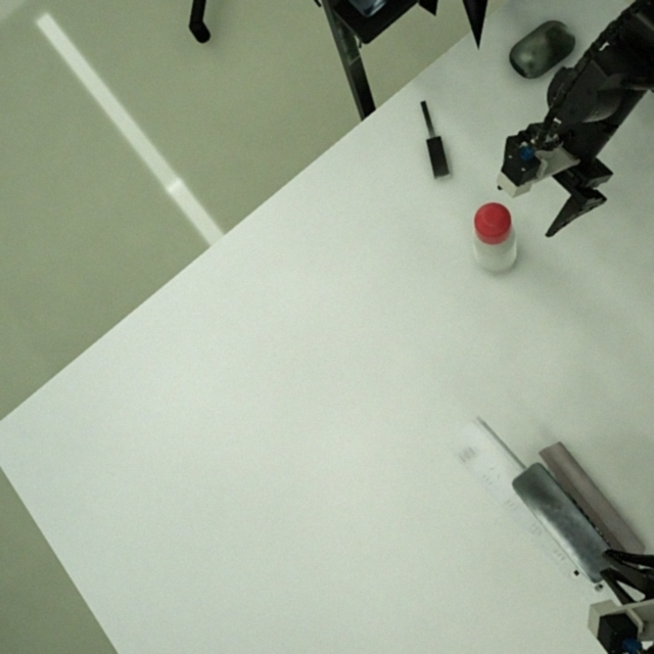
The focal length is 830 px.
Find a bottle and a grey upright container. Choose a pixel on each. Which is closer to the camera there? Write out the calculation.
Bottle: pixel (491, 254), depth ≈ 114.0 cm
Grey upright container: pixel (565, 513), depth ≈ 101.2 cm
Compare the depths: 101.2 < 114.0
Closer: grey upright container
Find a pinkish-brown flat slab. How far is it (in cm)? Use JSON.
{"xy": [580, 485], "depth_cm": 104.4}
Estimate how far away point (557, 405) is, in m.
1.167
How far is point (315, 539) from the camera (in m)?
1.202
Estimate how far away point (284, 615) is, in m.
1.188
